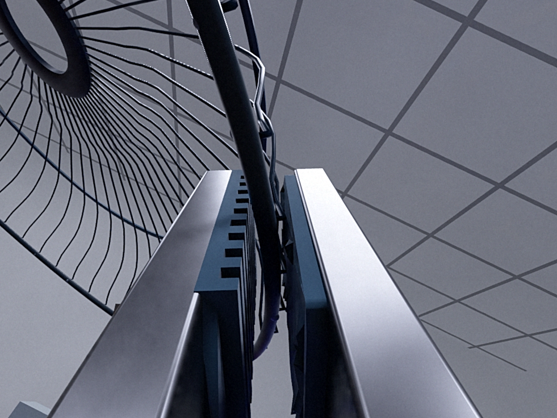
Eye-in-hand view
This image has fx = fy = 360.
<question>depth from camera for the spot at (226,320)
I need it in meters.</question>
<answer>0.034 m.</answer>
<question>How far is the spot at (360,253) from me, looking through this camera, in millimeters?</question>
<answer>39 mm.</answer>
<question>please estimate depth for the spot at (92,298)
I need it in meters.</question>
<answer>0.213 m.</answer>
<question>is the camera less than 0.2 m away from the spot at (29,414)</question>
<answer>No.</answer>
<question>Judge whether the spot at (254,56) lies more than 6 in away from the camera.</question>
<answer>No.</answer>
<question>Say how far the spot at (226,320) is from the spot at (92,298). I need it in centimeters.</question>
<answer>21.1 cm.</answer>
